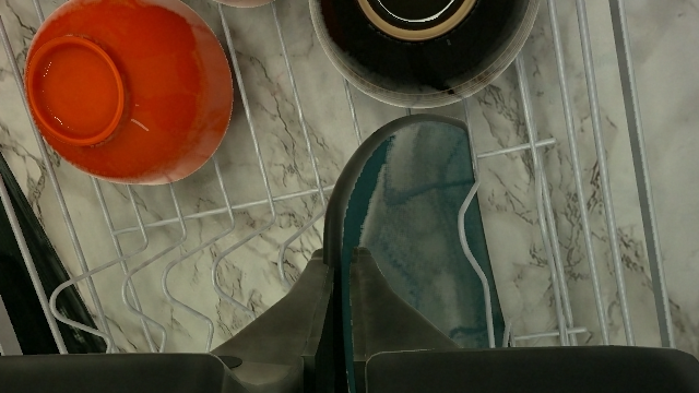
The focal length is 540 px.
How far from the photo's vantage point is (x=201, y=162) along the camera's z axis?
0.309m

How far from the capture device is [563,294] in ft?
1.000

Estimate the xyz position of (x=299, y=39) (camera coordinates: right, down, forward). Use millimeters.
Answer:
(-30, -94, 320)

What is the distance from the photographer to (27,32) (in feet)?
1.146

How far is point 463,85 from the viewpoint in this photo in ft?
0.821

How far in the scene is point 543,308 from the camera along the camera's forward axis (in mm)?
333

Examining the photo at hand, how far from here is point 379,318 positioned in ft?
0.310

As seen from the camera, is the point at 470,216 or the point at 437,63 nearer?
the point at 437,63

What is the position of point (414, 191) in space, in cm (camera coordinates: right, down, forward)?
(2.9, -0.2, 23.9)

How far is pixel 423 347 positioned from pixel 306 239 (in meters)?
0.273

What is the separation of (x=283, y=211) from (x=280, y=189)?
0.015 metres

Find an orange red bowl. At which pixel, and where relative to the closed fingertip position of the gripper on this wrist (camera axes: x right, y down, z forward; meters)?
(94,112), offset (-0.121, -0.054, 0.116)

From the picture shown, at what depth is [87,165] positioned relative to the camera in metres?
0.279

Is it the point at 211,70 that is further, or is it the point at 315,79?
the point at 315,79

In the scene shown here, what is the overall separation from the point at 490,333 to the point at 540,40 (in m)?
0.163

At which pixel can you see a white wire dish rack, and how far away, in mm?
[51, 311], 285 mm

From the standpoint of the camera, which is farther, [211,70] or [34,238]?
[34,238]

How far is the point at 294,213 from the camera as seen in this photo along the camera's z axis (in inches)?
13.64

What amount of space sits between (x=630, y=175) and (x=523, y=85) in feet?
0.292
